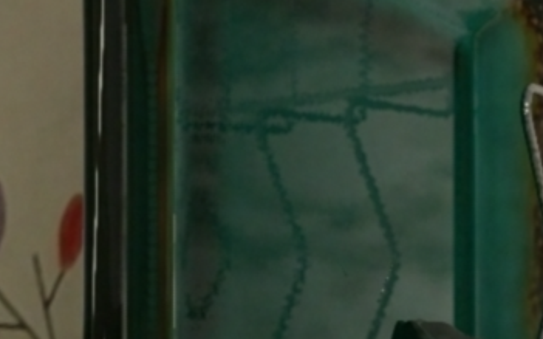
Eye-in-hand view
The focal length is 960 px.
How far off is the point at (95, 65) from the point at (214, 183) in inches? Return JSON.
=> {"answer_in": 2.1}
Relative to the camera, is the point at (536, 71) nearer than the point at (95, 65)? Return JSON.
=> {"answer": false}
Estimate the distance that separates the point at (279, 118) and the point at (239, 171). (in inches) Return JSON.
=> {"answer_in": 0.6}
Which is closer to the camera if you compare the point at (214, 183) and the point at (95, 135)? Return JSON.
=> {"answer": "point at (95, 135)"}
How far does the camera sit from the point at (203, 237) in inches? Return JSON.
=> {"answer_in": 5.4}
In this picture, how far from the camera is the point at (239, 171) in inches? Return JSON.
=> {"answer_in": 5.7}
What's the camera's distance to the point at (279, 118) in inches? Return JSON.
=> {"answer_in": 6.2}
I want to know how far the point at (203, 237) is from the point at (95, 135). (in inches) Return JSON.
=> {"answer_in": 2.0}
